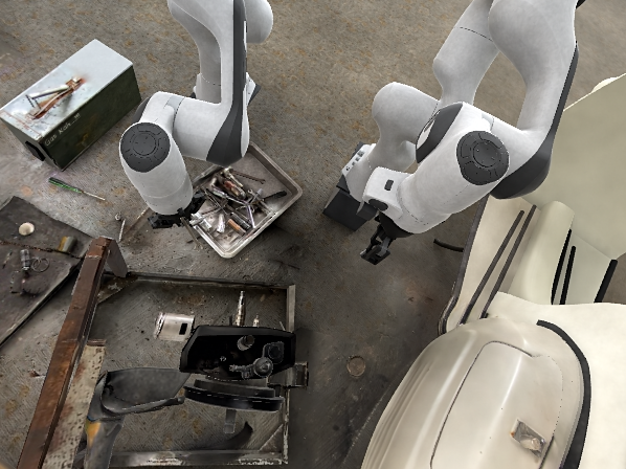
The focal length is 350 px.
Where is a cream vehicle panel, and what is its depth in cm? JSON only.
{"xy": [516, 393], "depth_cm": 54.9}
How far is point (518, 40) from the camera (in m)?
0.525
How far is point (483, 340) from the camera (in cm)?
65.1
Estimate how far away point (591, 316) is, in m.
0.662
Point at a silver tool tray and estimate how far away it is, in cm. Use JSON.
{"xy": [222, 242], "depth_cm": 117.5}
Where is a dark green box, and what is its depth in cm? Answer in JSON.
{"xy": [95, 86], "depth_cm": 110.1}
